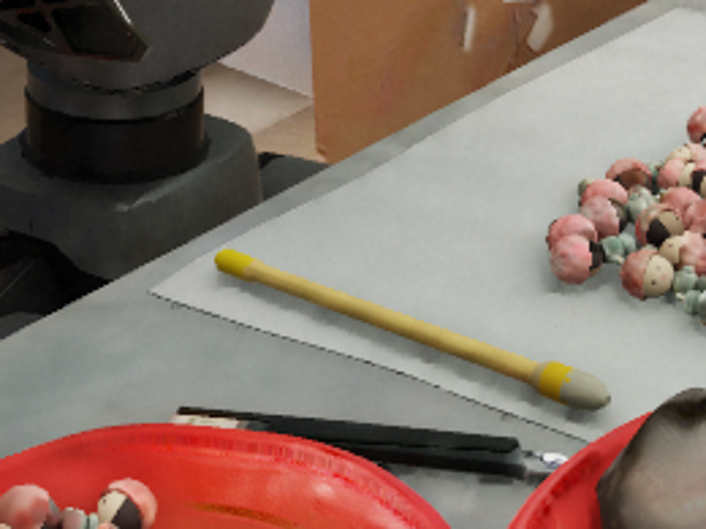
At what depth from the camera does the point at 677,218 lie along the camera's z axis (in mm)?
745

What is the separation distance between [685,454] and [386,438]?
143mm

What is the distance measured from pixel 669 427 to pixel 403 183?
336 mm

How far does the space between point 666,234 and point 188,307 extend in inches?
7.45

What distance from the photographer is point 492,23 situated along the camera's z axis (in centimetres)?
141.1

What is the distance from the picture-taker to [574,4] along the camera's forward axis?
1369mm

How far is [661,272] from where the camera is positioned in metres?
0.708

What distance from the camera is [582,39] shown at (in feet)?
3.271

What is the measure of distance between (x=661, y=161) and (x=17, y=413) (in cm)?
30.8

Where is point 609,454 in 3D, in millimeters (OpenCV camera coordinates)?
(72, 53, 526)

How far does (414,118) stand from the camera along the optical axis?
1.483 m

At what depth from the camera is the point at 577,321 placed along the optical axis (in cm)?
70.3

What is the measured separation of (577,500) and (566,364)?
0.157 m

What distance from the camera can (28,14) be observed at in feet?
1.568

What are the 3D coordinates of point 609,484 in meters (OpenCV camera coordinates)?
(0.070, 0.060, 0.509)

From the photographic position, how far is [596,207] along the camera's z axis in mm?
754

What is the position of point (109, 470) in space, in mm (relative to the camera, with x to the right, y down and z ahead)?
(-79, 67, 601)

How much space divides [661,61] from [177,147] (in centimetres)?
25.0
